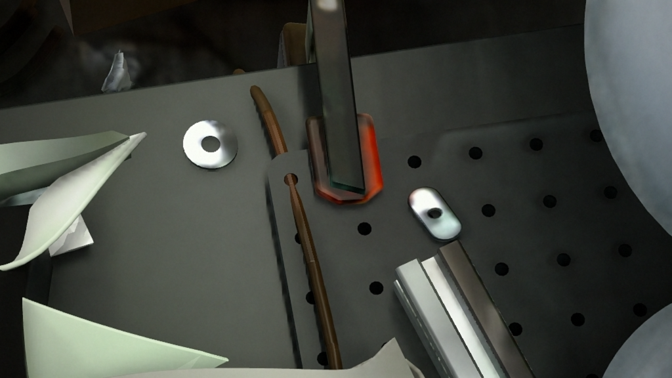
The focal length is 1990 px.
* **closest between the oblong metal plate at pixel (442, 228) and the spot at (83, 39):** The oblong metal plate at pixel (442, 228).
* **closest between the spot at (121, 58) and the spot at (27, 113):** The spot at (27, 113).
* **closest between the spot at (516, 361) and the spot at (303, 58):** The spot at (516, 361).
